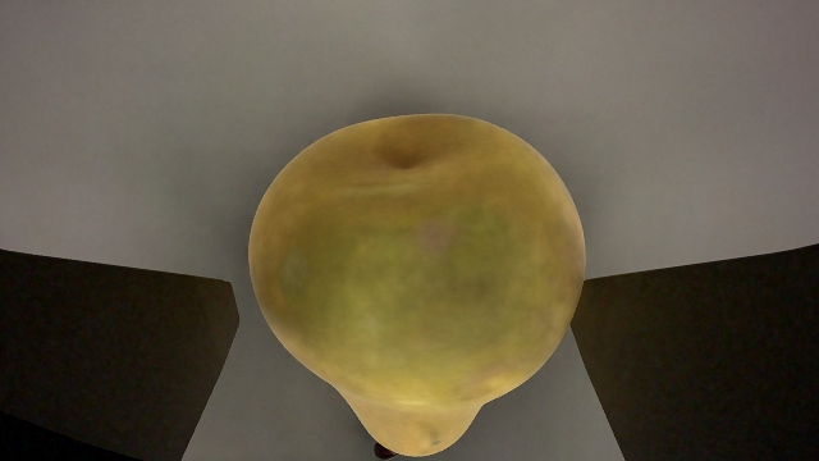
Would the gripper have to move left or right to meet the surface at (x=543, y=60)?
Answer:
Right.
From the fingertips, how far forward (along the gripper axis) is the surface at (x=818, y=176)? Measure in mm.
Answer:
49 mm.
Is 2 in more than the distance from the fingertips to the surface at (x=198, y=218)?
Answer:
No.
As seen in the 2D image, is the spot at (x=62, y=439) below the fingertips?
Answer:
Yes.
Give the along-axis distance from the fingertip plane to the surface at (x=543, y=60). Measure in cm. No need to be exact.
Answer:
6 cm.
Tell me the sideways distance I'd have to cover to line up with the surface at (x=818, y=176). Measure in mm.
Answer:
Right by 120 mm.
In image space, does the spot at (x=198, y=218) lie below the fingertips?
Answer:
No.
